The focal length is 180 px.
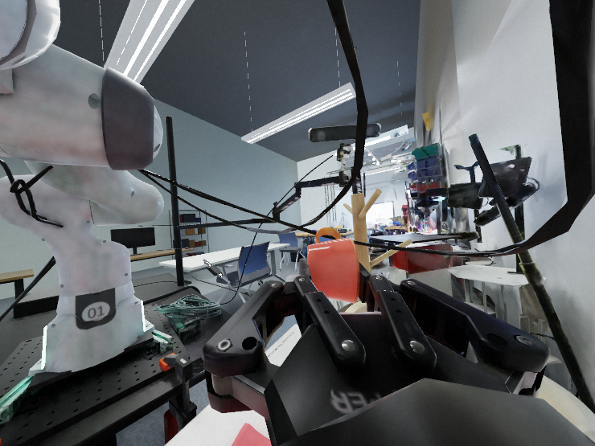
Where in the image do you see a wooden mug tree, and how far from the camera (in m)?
(359, 204), 0.316 m

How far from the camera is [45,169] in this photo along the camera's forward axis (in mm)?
247

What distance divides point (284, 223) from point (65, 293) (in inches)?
18.60

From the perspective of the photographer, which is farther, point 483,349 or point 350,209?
point 350,209

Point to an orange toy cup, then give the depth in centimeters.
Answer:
[343,269], 14.3 centimeters

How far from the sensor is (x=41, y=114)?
13.9 cm

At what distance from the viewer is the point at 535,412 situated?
0.034 meters

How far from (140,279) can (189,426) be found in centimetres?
124.2

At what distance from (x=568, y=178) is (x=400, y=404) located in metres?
0.105

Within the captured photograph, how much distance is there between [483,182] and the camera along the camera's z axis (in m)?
0.918

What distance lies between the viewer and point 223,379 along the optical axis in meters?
0.068

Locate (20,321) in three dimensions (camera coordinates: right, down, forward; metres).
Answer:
(-1.022, 0.362, 0.635)

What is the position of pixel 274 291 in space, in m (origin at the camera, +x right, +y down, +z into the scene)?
(-0.014, 0.041, 0.109)

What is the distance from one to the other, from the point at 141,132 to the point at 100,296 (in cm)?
39.5

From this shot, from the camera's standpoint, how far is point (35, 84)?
13.3 cm

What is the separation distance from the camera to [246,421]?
281 mm

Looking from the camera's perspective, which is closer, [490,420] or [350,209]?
[490,420]

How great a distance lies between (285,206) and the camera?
2.192 feet

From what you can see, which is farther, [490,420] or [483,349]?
[483,349]
